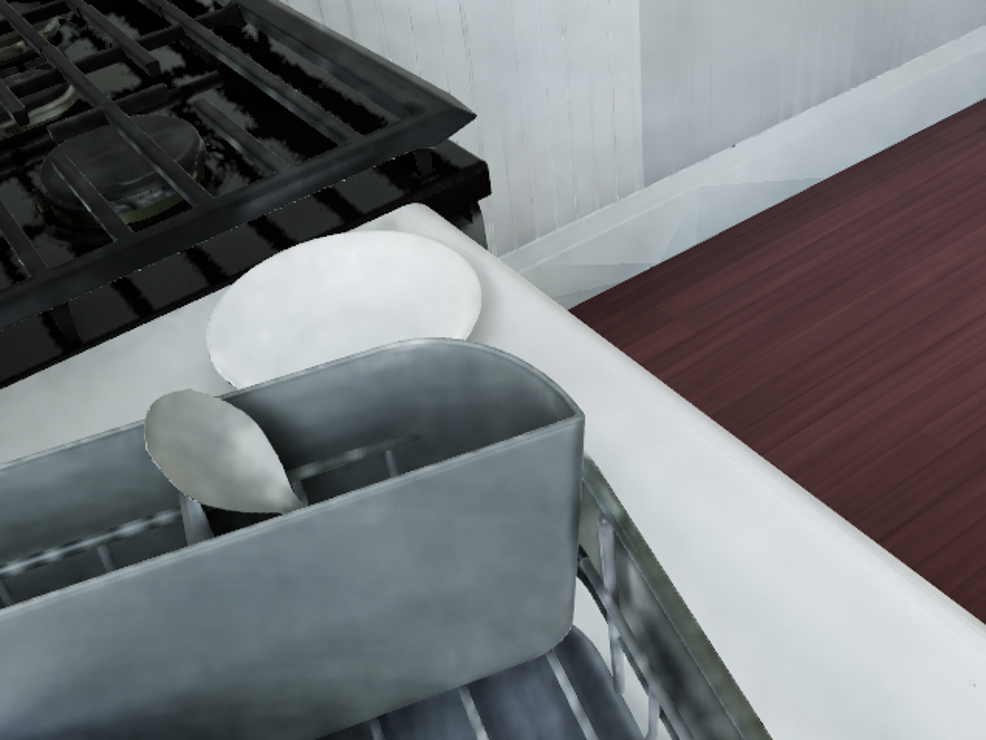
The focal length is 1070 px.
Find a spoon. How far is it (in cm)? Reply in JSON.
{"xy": [248, 477], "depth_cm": 30.1}
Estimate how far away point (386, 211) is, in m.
0.671
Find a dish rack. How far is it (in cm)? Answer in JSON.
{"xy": [718, 737], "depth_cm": 27.5}
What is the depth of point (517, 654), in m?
0.338
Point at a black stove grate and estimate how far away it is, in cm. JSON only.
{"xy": [311, 41], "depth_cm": 78.8}
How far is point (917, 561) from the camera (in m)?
1.494
